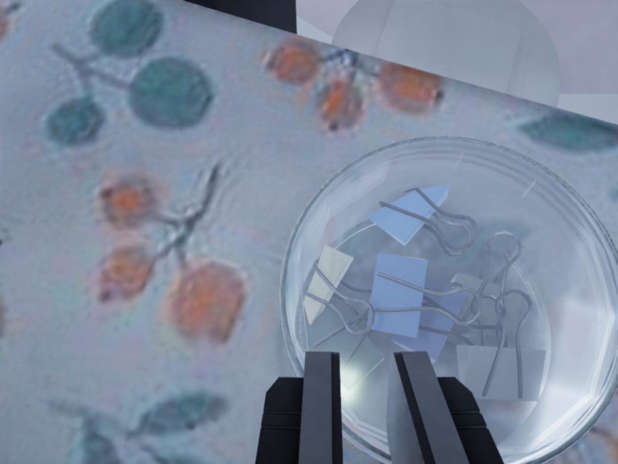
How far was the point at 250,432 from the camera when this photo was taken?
208 mm

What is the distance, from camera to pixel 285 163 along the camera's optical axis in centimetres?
24.2

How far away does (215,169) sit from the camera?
0.792ft

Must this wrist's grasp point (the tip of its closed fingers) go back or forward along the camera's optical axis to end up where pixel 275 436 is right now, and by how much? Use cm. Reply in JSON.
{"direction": "back", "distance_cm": 1.7}

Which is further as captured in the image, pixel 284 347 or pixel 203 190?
pixel 203 190

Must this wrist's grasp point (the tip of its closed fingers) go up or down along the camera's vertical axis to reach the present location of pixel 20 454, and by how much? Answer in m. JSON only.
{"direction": "down", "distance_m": 0.039}

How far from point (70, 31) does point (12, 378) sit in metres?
0.144

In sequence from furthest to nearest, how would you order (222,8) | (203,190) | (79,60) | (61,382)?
(222,8) → (79,60) → (203,190) → (61,382)

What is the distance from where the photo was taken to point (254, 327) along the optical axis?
220 millimetres

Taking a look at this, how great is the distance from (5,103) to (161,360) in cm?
12.5

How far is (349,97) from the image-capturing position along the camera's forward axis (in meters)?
0.252

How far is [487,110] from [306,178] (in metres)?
0.079

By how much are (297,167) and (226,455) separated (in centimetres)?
10.7

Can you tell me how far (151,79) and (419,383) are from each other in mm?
190

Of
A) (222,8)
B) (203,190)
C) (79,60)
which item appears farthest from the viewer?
(222,8)

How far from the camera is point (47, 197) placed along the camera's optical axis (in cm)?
23.8

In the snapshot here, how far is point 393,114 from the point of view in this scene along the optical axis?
0.818ft

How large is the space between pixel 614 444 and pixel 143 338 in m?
0.164

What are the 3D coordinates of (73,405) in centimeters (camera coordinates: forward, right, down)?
(21.1, -8.0, 5.9)

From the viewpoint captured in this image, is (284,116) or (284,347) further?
(284,116)

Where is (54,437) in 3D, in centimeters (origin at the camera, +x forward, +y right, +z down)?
(20.8, -8.5, 6.9)

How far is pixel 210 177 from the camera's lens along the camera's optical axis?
0.240 meters

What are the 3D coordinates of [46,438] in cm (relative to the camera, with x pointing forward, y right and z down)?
(20.8, -8.7, 6.9)

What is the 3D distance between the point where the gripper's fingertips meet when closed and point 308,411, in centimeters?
2.1

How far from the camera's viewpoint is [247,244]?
0.757 feet

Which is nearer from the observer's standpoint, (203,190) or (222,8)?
(203,190)

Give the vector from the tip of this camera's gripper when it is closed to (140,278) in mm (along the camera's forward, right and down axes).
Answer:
(106, -72, -18)
